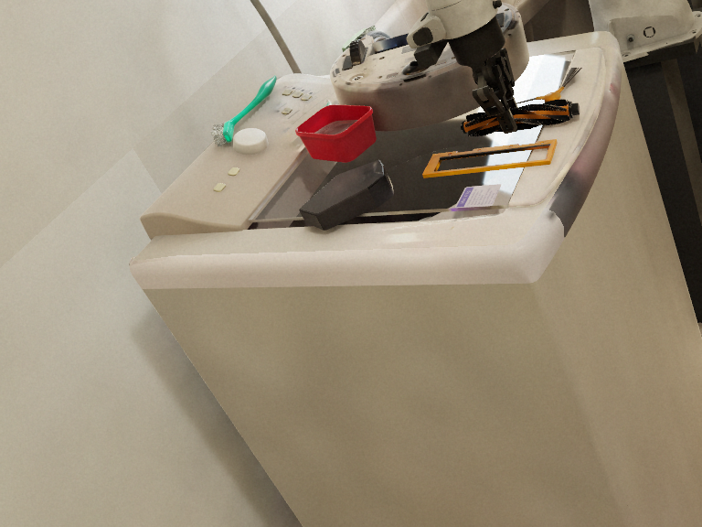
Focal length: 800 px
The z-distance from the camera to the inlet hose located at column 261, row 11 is 1.71 metres.
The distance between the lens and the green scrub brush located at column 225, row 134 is 1.45 metres.
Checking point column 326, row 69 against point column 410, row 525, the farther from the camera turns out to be point column 326, row 69.
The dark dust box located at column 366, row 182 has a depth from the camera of 1.17 metres.
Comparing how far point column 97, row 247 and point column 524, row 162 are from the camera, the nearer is point column 524, row 162.
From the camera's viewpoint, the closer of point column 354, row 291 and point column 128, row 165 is point column 354, row 291.
